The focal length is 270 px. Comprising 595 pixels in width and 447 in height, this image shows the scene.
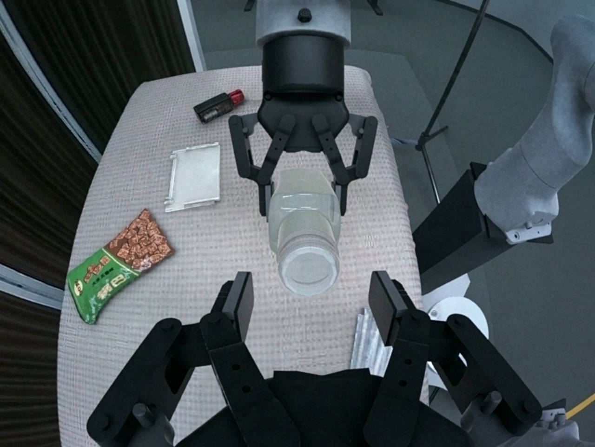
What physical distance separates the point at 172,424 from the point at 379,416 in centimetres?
38.8

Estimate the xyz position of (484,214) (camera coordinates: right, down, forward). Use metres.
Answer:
(0.351, -0.017, 0.426)

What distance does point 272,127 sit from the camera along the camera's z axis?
0.760 feet

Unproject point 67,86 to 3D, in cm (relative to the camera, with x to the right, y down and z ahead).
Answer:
(-63.6, -37.8, 49.0)

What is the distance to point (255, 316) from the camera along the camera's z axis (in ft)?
1.18

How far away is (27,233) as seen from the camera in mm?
433

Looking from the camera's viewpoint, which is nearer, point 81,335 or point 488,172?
point 81,335

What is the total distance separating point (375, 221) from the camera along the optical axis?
0.42 m

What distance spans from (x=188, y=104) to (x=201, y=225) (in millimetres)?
319

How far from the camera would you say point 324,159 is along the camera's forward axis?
47.6 cm

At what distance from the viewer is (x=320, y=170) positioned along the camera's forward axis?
0.47 m

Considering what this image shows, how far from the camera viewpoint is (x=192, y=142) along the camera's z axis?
496 mm

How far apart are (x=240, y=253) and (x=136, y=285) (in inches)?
7.12

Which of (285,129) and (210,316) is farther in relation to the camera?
(285,129)

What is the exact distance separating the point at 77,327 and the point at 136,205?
0.819ft

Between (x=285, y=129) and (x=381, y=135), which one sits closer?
(x=285, y=129)

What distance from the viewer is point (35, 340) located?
1.362ft
